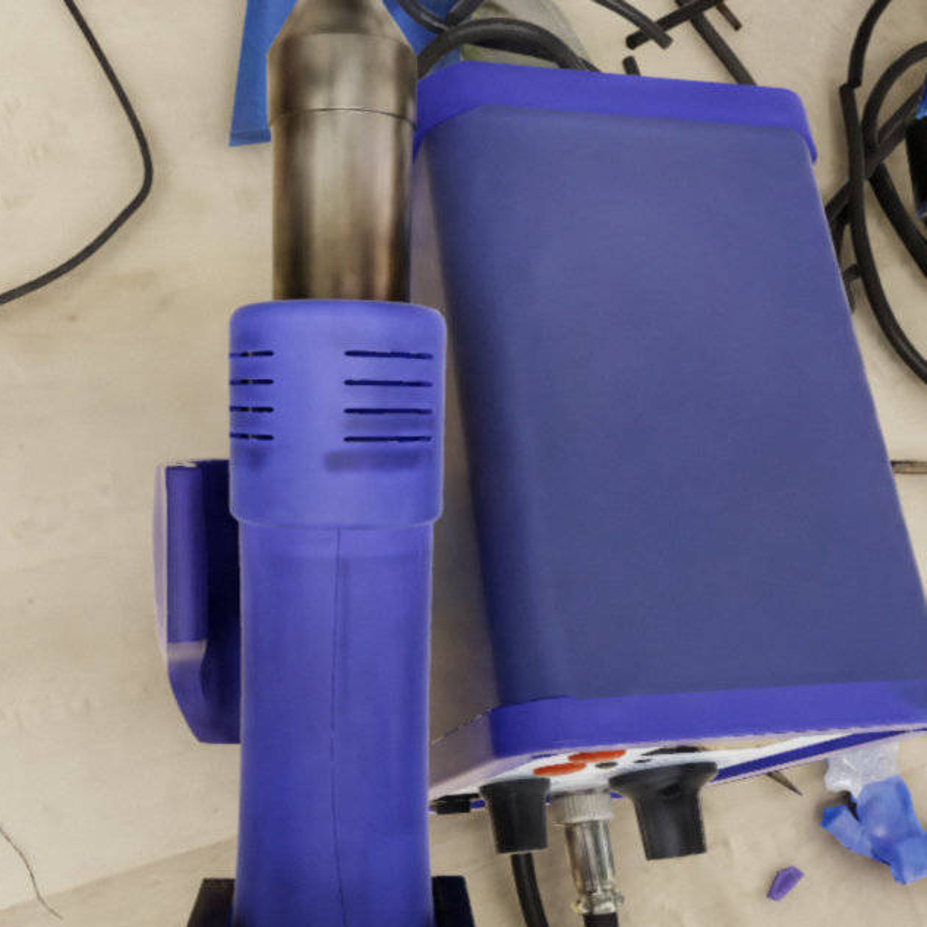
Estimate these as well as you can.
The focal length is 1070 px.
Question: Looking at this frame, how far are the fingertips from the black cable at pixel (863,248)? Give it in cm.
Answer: 34.0 centimeters

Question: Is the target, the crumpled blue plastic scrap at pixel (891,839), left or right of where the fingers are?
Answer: Right

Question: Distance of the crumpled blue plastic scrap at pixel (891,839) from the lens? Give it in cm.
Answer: 33.8 centimeters

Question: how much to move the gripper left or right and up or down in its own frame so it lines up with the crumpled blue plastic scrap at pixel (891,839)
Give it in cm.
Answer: 17.3 centimeters right / 3.2 centimeters down

